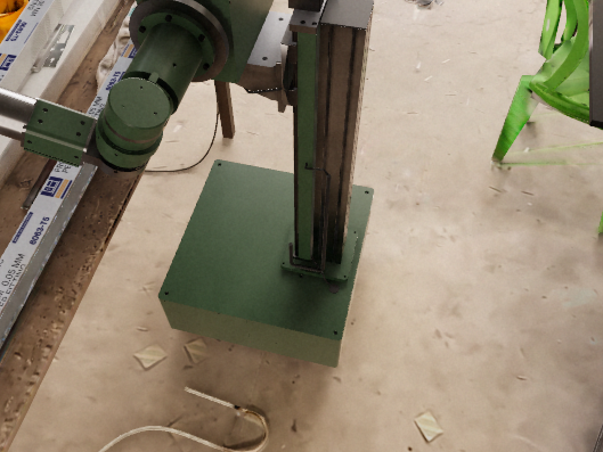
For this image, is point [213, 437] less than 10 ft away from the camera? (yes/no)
Yes.
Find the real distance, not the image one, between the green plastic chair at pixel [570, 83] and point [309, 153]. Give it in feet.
Around 3.2 ft.
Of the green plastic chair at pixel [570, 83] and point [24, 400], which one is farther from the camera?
The green plastic chair at pixel [570, 83].
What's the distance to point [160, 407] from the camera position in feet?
Around 5.6 ft.
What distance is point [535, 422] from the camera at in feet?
Around 5.6 ft.
